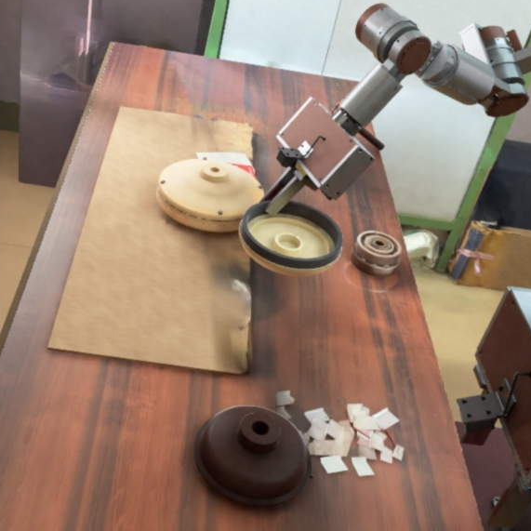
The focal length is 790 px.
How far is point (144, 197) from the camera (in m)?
1.37
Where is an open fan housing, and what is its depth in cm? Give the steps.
Location: (311, 245)
Edges: (239, 225), (342, 251)
Span in pixels = sqrt((342 - 239)^2 + (251 - 225)^2) = 106 px
True span ≈ 15.3 cm
Depth = focal length * true span / span in pixels = 790 * 15.3 / 106 = 114.0 cm
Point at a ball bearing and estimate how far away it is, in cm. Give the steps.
Location: (378, 247)
Edges: (357, 241), (399, 255)
Span in pixels = sqrt((399 - 357)^2 + (255 - 241)^2) = 44 px
True span ≈ 7.2 cm
Depth = focal length * true span / span in pixels = 790 * 7.2 / 44 = 129.3 cm
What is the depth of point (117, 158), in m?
1.46
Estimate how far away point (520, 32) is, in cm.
223.6
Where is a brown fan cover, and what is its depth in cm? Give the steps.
Location: (239, 453)
Edges: (222, 411), (283, 502)
Span in pixels = sqrt((283 - 222)^2 + (502 - 411)^2) = 110 px
True span ≈ 12.9 cm
Depth = focal length * true span / span in pixels = 790 * 12.9 / 110 = 92.6 cm
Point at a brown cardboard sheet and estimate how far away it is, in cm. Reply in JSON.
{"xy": [133, 250], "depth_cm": 124.4}
